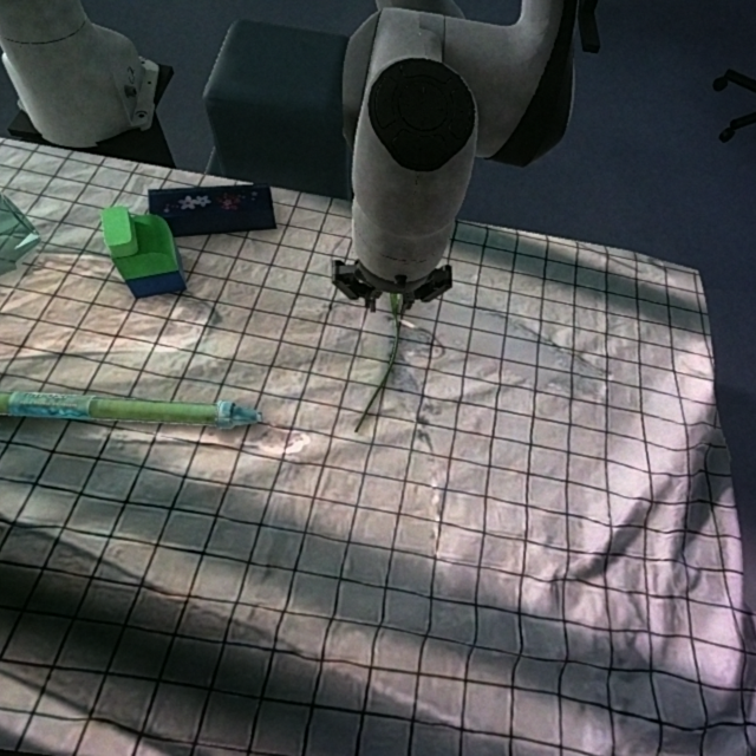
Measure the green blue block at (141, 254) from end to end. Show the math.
Real span: about 7.3 cm
Edge pixels: (134, 216), (145, 276)
Span in pixels = sqrt((145 - 134)^2 + (276 - 216)^2) = 61 px
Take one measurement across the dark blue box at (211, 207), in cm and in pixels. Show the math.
Real span: about 6.3 cm
Edge pixels: (210, 186), (213, 233)
Span in pixels = sqrt((213 - 210)^2 + (233 - 186)^2) = 47 px
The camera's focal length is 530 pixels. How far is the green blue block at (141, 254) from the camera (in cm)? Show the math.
Distance = focal length * real span / span in pixels = 530 * 7.3 / 61 = 63.4 cm
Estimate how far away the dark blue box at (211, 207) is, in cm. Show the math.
Distance = focal length * real span / span in pixels = 530 * 6.3 / 47 = 71.0 cm
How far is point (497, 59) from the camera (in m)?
0.39
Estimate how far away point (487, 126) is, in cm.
41.2
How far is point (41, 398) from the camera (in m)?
0.57
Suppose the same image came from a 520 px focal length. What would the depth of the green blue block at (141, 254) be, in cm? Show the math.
Distance = focal length * real span / span in pixels = 520 * 7.3 / 61 = 62.2 cm
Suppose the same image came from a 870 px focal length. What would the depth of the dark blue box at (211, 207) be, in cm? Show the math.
Distance = focal length * real span / span in pixels = 870 * 6.3 / 47 = 116.6 cm
